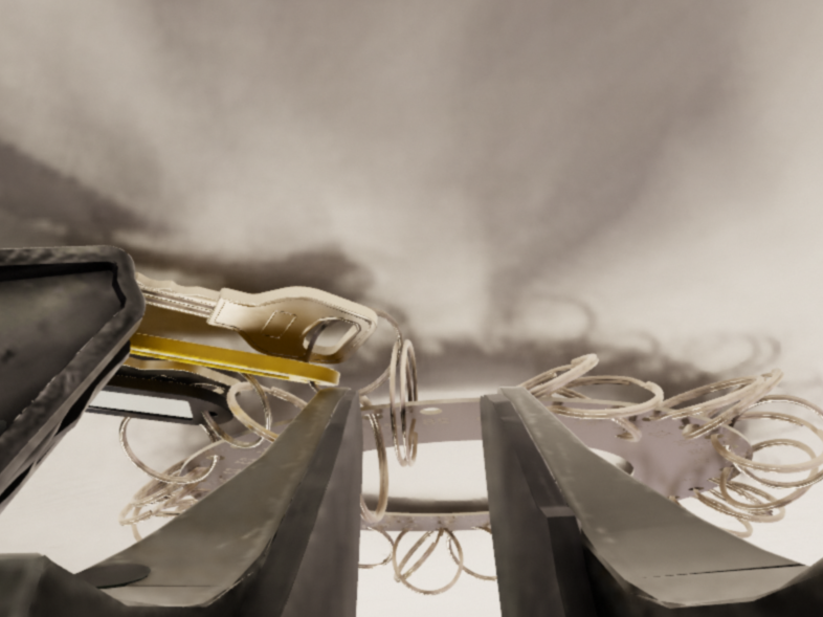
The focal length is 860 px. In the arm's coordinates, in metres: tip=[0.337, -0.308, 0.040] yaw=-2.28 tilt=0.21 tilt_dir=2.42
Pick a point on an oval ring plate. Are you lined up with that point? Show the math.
Oval ring plate: pixel (642, 439)
Where the gripper would land: (417, 305)
Offset right in the picture ~ 0.047 m
Offset up in the picture ~ -0.045 m
Picture right, in the arm's axes = (cos(yaw), sin(yaw)) = (cos(-2.28), sin(-2.28)) = (-0.651, -0.759)
Picture up, in the arm's axes = (-sin(yaw), cos(yaw)) = (0.759, -0.651)
Move = offset right * picture right + offset up * picture up = 0.047 * (-0.651, -0.759) + (-0.045) * (0.759, -0.651) = (-0.065, -0.006) m
Goal = tip + move = (0.337, -0.308) + (-0.065, -0.006) = (0.272, -0.314) m
Distance to move = sqrt((-0.065)**2 + (-0.006)**2) = 0.065 m
Lined up (within 0.02 m)? 0.065 >= 0.02, so no
